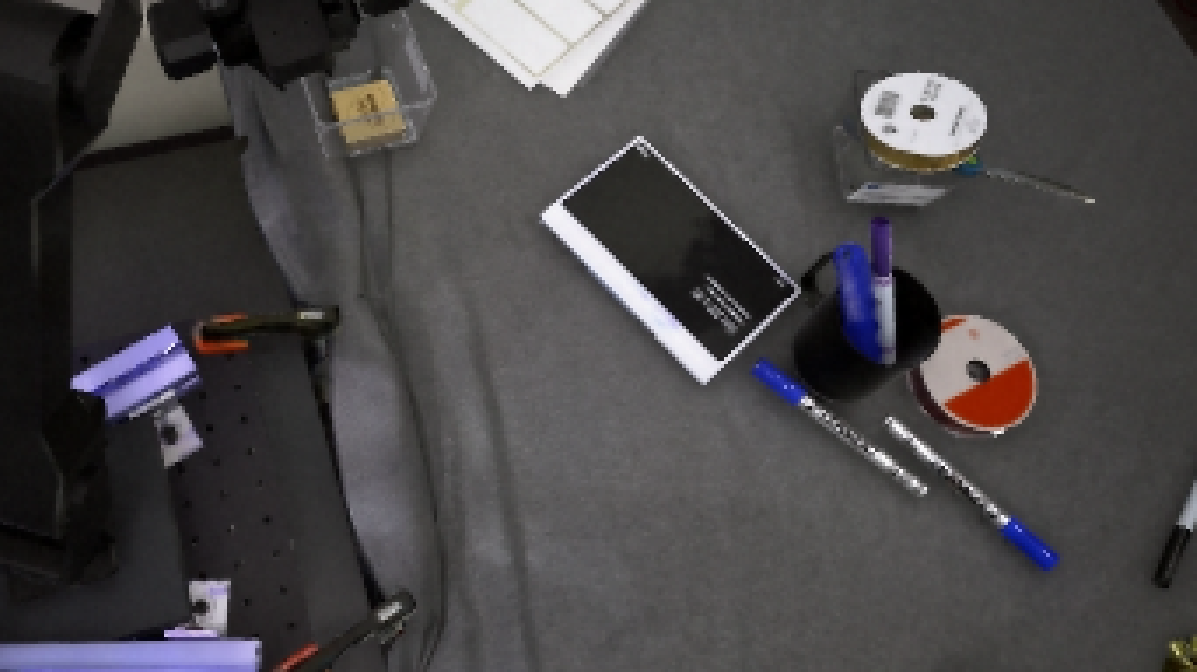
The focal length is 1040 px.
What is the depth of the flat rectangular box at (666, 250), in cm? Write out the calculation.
True size ≈ 19.2 cm
Endpoints: (591, 173), (752, 338)
Apparent size = sqrt((752 - 591)^2 + (338 - 173)^2) = 231 px
Distance = focal length * true size / apparent size = 1040 * 19.2 / 231 = 86.4 cm
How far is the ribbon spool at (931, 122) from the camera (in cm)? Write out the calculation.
True size ≈ 9.9 cm
Endpoints: (861, 122), (987, 122)
Apparent size = 987 - 861 = 126 px
Distance = focal length * true size / apparent size = 1040 * 9.9 / 126 = 81.7 cm
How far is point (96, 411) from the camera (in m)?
0.597
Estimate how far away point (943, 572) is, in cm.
79.9
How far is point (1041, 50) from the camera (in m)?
1.032
